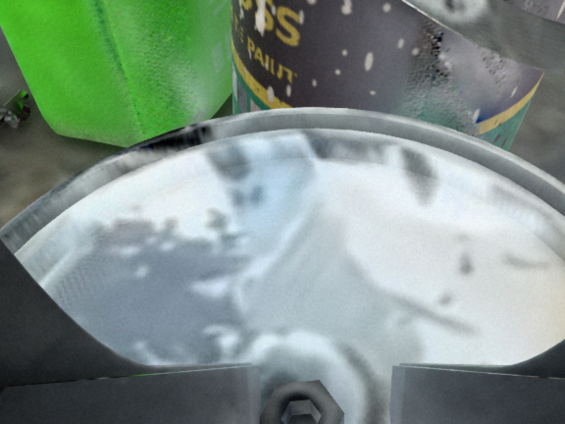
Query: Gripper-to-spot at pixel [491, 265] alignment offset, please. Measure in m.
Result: right by 0.038 m, up by 0.000 m
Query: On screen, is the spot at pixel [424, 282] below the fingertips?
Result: no
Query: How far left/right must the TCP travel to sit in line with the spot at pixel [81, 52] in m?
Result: left by 0.124 m
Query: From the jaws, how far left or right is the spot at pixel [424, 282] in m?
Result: right by 0.022 m
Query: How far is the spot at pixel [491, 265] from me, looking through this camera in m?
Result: about 0.151 m
